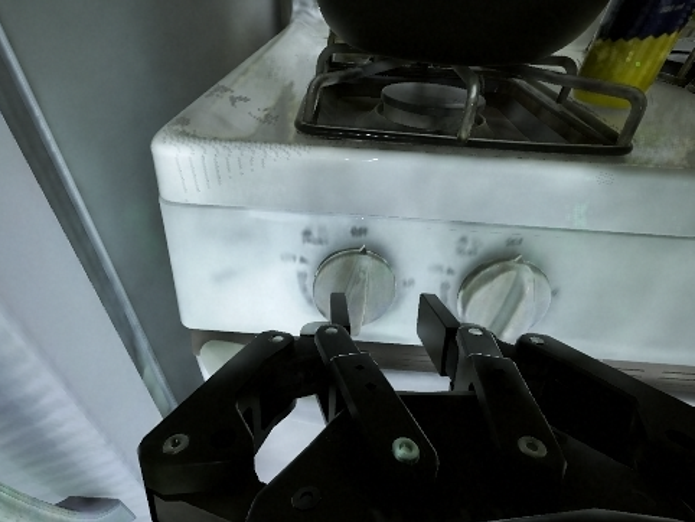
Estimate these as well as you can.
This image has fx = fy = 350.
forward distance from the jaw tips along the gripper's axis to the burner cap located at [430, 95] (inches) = 6
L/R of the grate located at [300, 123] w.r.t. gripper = left
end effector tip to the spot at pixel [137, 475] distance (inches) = 9
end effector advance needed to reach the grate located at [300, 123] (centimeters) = 9
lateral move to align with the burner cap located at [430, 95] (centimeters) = right by 6
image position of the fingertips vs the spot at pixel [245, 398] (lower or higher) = higher
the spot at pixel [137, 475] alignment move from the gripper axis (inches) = left by 6, then down by 6
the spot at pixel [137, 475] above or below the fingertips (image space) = below
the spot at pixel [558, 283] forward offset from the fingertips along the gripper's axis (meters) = 0.04
